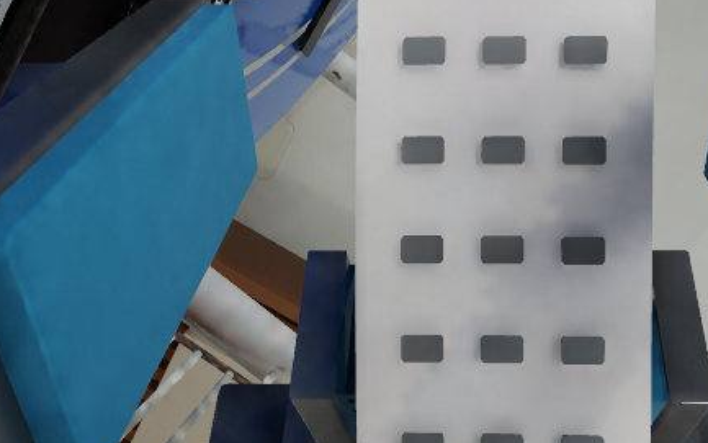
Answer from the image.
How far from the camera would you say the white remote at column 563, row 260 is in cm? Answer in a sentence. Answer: It's about 9.0 cm away.
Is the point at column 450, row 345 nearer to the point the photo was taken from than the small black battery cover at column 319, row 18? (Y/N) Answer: Y
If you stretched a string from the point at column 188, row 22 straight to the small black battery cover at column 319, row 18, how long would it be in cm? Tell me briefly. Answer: Estimated: 32.2 cm.
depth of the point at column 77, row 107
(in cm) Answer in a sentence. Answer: I'd estimate 5.8 cm.
